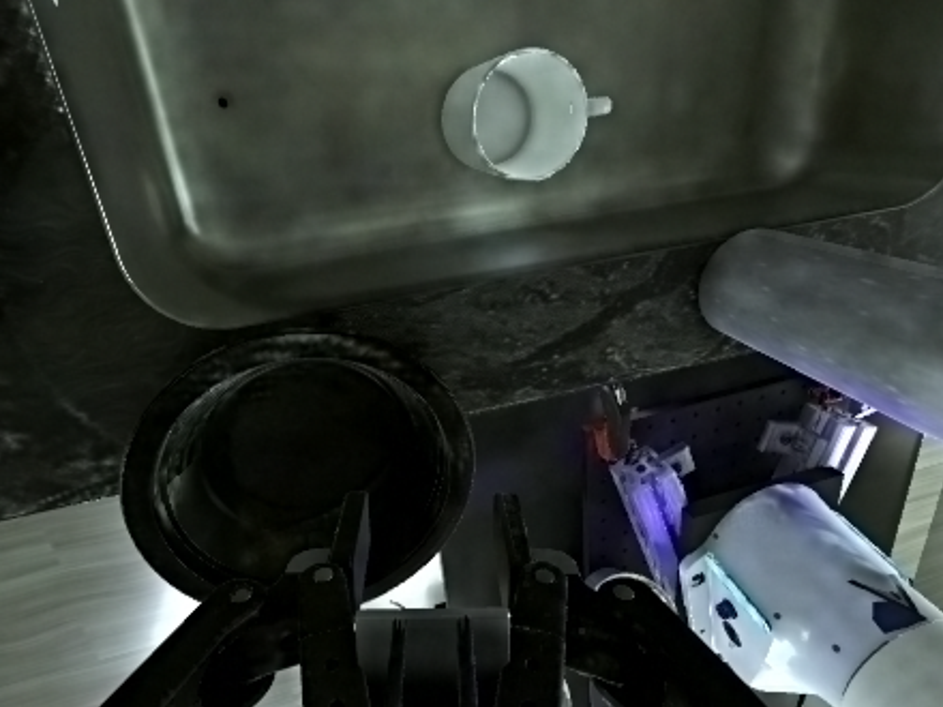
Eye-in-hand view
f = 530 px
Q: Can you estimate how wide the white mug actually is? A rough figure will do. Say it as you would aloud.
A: nine centimetres
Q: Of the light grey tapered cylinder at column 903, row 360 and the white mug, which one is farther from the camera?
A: the white mug
